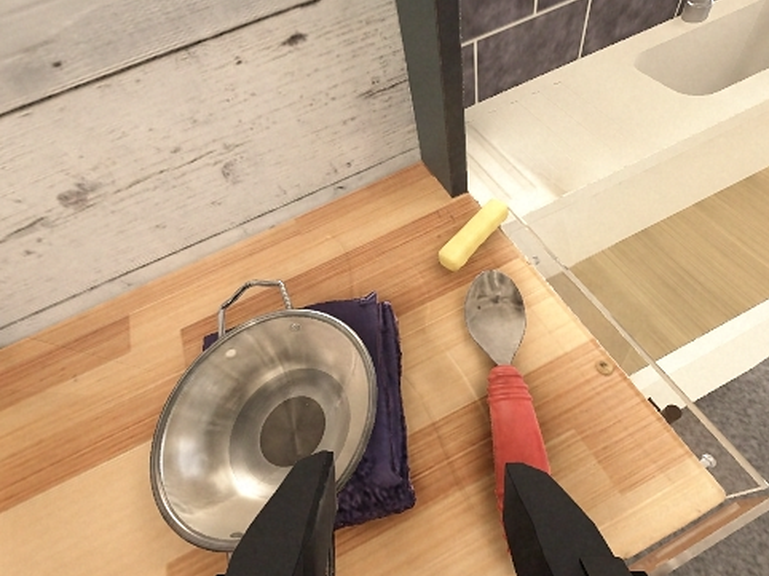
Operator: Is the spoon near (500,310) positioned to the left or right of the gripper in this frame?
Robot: Right
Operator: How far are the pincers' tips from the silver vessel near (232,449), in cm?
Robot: 10.8 cm
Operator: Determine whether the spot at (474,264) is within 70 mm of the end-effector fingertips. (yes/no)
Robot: No
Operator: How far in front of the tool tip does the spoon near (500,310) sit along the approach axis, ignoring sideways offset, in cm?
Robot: 9.9 cm
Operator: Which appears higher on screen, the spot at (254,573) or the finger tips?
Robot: The finger tips
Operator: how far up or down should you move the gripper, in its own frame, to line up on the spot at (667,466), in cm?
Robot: 1.9 cm down
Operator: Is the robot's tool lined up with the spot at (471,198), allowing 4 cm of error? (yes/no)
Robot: No
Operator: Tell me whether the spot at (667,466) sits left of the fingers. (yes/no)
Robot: No
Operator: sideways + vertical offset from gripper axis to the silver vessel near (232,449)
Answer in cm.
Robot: 8.7 cm to the left and 2.5 cm down
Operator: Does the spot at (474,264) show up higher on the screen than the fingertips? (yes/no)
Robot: Yes
